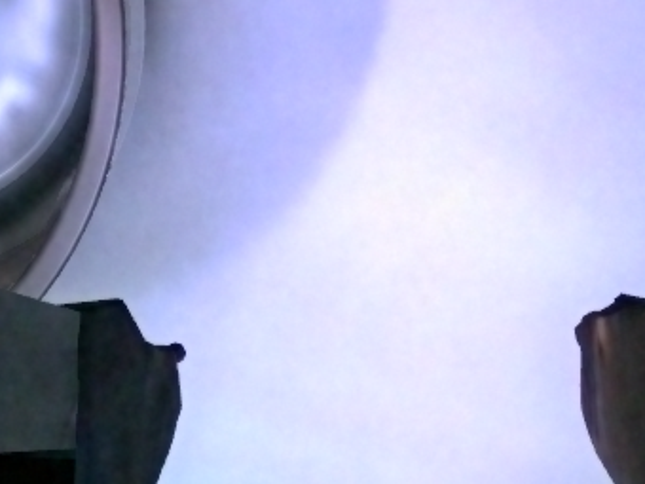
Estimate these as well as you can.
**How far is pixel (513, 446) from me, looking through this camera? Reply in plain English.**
Pixel (513, 446) is at a depth of 24.6 cm.

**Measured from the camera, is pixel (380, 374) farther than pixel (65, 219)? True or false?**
true

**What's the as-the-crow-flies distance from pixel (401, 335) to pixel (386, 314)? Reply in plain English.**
Straight-line distance, pixel (401, 335) to pixel (386, 314): 0.5 cm.

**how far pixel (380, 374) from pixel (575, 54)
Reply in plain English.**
Pixel (380, 374) and pixel (575, 54) are 6.8 cm apart.

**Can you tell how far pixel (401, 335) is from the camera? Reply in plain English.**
Pixel (401, 335) lies at roughly 24.4 cm from the camera.

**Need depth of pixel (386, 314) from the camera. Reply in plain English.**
From the viewpoint of this photo, pixel (386, 314) is 24.4 cm away.

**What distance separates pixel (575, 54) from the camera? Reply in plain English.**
From where the picture was taken, pixel (575, 54) is about 22.8 cm away.

